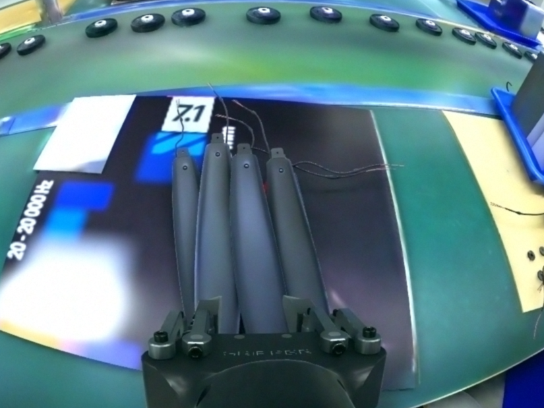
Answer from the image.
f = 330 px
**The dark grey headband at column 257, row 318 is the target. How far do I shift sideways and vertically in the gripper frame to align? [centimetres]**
right 0.5 centimetres, down 2.3 centimetres

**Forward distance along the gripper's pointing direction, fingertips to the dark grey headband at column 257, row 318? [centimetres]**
roughly 2.5 centimetres

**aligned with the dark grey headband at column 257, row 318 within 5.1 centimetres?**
yes

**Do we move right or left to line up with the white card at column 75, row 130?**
left

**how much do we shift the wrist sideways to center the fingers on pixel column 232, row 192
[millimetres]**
left 15 millimetres

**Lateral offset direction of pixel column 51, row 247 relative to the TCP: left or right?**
left

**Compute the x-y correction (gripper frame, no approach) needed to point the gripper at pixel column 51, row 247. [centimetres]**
left 21.8 centimetres, up 2.0 centimetres

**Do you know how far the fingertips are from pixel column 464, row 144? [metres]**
roughly 0.434 metres

